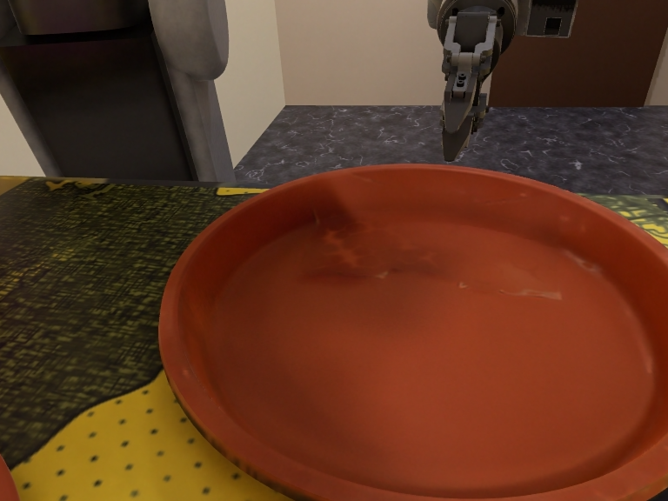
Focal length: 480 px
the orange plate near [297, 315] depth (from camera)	25 centimeters
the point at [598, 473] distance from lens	17 centimeters
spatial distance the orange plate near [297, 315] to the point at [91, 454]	11 centimeters
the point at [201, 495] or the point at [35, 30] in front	The point at [201, 495]
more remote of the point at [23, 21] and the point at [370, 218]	The point at [23, 21]
